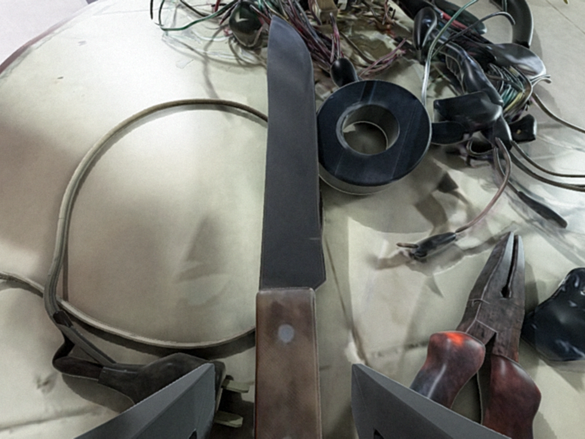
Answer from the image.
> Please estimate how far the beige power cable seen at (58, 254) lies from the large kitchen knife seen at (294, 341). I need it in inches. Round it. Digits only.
5
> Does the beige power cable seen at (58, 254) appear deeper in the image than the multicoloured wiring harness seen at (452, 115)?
No.
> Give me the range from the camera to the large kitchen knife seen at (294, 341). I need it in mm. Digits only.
93
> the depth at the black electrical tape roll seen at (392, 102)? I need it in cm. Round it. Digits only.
15
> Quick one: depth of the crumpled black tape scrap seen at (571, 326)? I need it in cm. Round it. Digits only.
12
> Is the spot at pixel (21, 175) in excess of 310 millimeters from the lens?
No.
